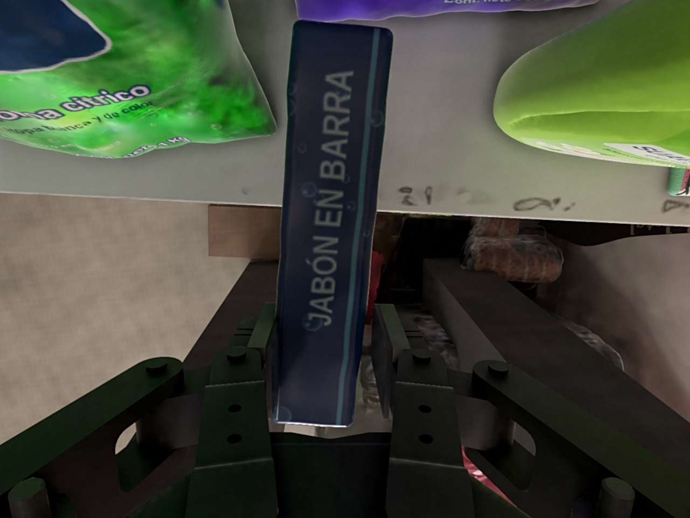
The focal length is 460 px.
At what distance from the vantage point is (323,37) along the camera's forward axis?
121 millimetres

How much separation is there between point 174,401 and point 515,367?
83 mm

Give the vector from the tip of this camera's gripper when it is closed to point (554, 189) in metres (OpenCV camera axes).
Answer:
(0.136, -0.070, 0.127)

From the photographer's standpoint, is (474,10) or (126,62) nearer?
(126,62)

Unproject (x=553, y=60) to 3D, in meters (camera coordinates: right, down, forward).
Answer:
(0.082, -0.078, 0.180)

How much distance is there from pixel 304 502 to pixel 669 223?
12.31 inches

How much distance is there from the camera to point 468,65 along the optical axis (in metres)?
0.265

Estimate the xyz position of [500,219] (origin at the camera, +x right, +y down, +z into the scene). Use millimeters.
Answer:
(370, -93, 1085)

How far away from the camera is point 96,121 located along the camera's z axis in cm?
19.5

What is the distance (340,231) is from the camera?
0.436 ft

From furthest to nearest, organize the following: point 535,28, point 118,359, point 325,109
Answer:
point 118,359 > point 535,28 > point 325,109

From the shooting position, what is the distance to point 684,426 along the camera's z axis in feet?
1.601

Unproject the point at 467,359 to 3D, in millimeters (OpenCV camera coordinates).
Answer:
(225, 184, 837)

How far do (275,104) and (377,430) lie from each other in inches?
32.54

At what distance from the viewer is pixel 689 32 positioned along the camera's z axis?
0.113m

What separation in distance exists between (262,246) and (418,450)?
1.181 metres

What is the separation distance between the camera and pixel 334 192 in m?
0.130

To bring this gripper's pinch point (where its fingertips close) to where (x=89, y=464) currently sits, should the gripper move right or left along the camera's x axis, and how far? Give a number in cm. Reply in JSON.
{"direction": "left", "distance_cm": 4.3}

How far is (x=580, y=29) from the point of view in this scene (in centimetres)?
16.6

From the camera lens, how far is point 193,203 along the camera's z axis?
1219mm

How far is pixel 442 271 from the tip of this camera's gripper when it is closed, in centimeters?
96.6

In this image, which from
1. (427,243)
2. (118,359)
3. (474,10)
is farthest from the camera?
(118,359)

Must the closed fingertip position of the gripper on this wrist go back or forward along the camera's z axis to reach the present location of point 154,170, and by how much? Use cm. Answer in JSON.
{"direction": "forward", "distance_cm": 11.6}

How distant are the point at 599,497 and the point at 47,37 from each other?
174 mm

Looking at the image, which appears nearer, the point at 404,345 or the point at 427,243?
the point at 404,345

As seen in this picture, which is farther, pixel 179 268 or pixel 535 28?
pixel 179 268

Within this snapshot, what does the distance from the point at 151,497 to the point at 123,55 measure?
40.8 cm
